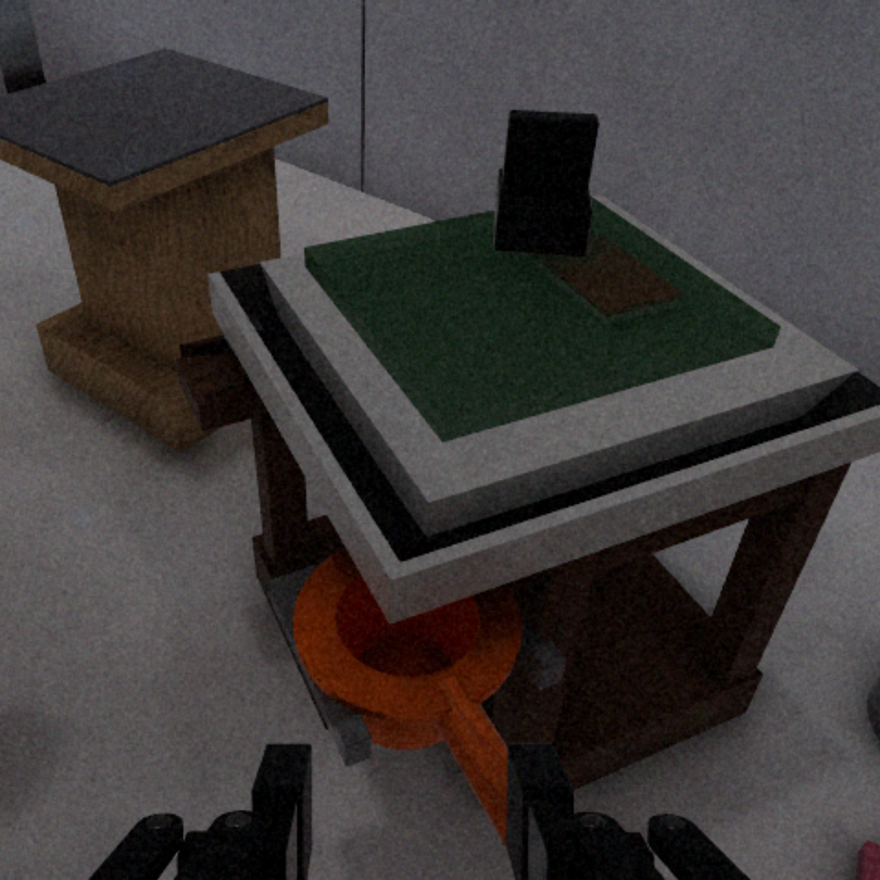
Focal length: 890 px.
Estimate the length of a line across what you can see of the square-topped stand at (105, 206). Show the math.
Actual size ≈ 17.1 cm
Edges: (48, 369), (161, 49)
Size in the image = √((161 - 48)² + (369 - 49)²) = 339 px
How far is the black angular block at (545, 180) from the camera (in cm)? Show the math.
Actual size ≈ 4.1 cm
Edges: (539, 254), (551, 112)
Size in the image = √((551 - 539)² + (254 - 112)²) = 143 px
Distance from the camera = focal length × actual size / size in the image = 890 × 4.1 / 143 = 25.5 cm
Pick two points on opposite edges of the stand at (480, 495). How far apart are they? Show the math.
Actual size ≈ 20.8 cm
Edges: (260, 583), (835, 355)
Size in the image = √((835 - 260)² + (583 - 355)²) = 619 px
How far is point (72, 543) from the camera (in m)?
0.38
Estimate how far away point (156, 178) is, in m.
0.34
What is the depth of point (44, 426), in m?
0.44
